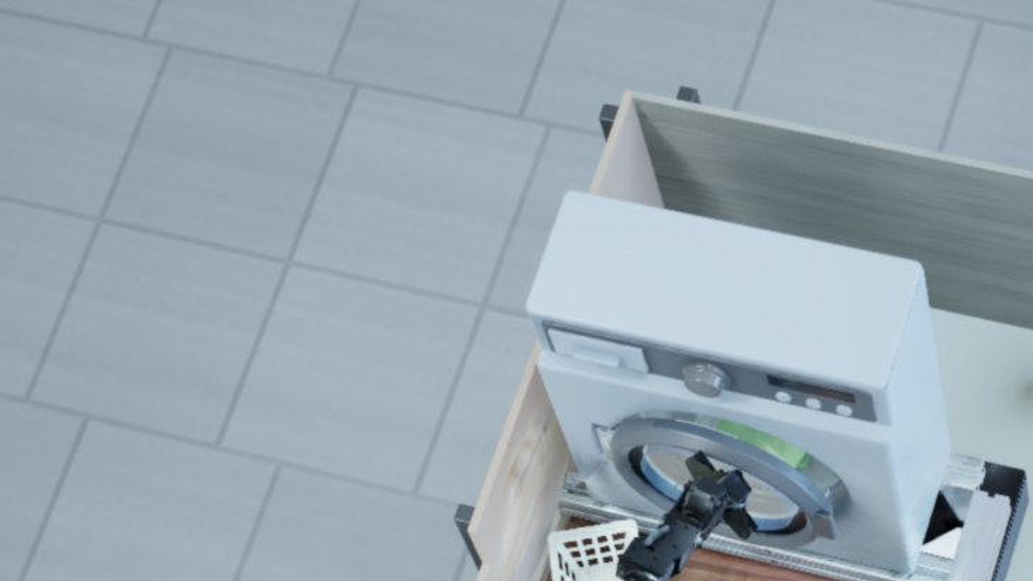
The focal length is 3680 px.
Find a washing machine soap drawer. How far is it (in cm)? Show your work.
Position in the image: (567, 340)
Opposite edges: (551, 340), (645, 361)
Size in pixels = √((645 − 551)² + (361 − 340)²) = 96 px
True size ≈ 10.1 cm
Distance from the camera = focal length × true size ÷ size in pixels = 3680 × 10.1 ÷ 96 = 387.2 cm
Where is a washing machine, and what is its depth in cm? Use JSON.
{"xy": [823, 320], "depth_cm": 363.4}
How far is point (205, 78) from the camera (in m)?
5.511
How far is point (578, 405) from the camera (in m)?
3.848
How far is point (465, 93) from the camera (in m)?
5.409
